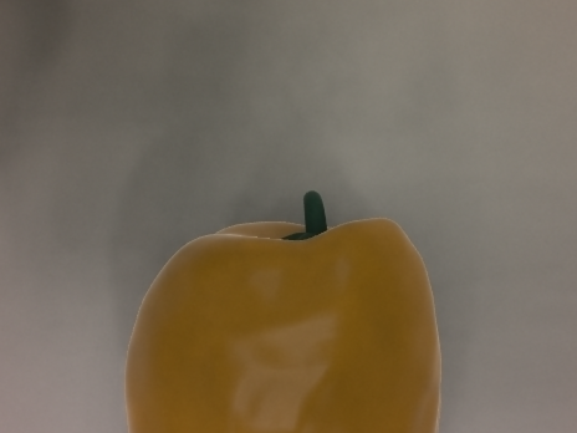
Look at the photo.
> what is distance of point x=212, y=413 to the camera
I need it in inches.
5.3
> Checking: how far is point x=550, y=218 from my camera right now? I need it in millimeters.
206
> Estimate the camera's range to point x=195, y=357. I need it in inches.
5.3
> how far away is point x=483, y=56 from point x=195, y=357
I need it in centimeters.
12.7
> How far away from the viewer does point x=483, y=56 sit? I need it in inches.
8.1
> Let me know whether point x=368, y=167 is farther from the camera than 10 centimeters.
Yep
